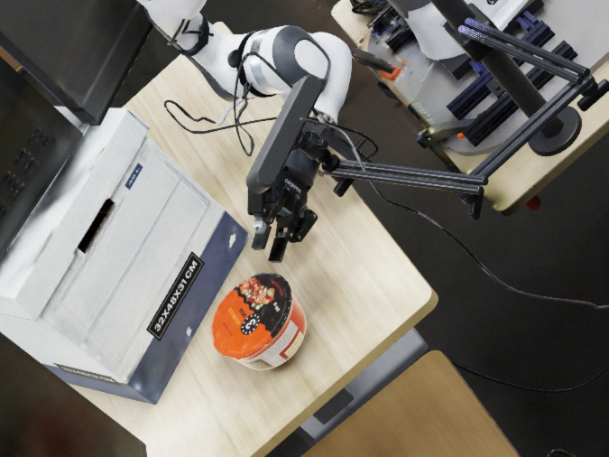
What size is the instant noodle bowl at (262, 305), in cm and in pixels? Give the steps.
Actual size ≈ 13.6 cm
Edge pixels: (215, 348), (298, 302)
Size in the image = sqrt((298 - 215)^2 + (348 - 302)^2) = 95 px
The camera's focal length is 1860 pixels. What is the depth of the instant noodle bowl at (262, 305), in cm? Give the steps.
Depth = focal length * actual size / size in the image = 1860 * 13.6 / 95 = 266.3 cm
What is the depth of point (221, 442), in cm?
263.6
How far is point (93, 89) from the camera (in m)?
2.69
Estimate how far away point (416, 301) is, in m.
2.57
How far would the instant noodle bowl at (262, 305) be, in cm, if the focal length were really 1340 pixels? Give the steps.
Depth = focal length * actual size / size in the image = 1340 * 13.6 / 95 = 191.8 cm
